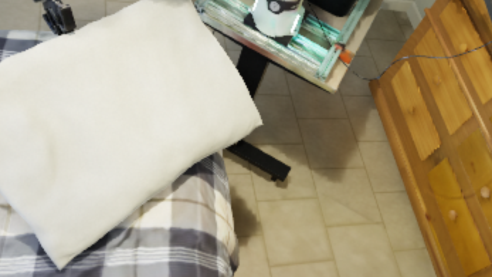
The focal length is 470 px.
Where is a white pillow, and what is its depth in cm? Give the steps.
Position in the image: (122, 85)
Opposite edges: (51, 38), (161, 191)
Span in pixels = √((161 − 51)² + (191 − 38)²) = 188 px
Real span ≈ 45.3 cm
Depth = focal length × real span / span in pixels = 470 × 45.3 / 188 = 113.2 cm
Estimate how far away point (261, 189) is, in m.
2.163
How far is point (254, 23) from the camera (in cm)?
156.7
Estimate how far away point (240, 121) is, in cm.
136.3
